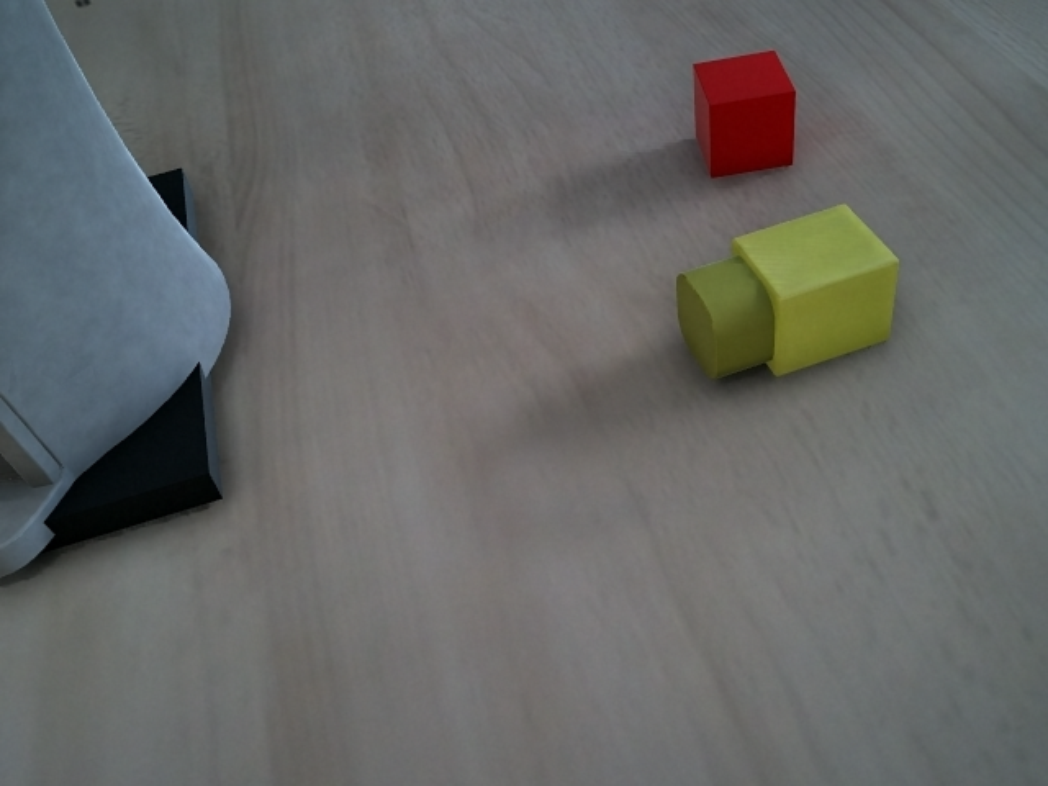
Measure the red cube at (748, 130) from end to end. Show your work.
Actual size: about 4.1 cm
Opposite edges: (736, 57), (755, 170)
Size in pixels = sqrt((755 - 736)^2 + (170 - 57)^2) = 115 px
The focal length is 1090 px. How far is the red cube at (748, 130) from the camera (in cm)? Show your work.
Depth = focal length * actual size / size in pixels = 1090 * 4.1 / 115 = 38.9 cm
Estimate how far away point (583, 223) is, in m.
0.39
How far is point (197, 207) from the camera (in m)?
0.43
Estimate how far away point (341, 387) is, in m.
0.34
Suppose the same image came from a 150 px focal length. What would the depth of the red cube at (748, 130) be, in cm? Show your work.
Depth = focal length * actual size / size in pixels = 150 * 4.1 / 115 = 5.3 cm
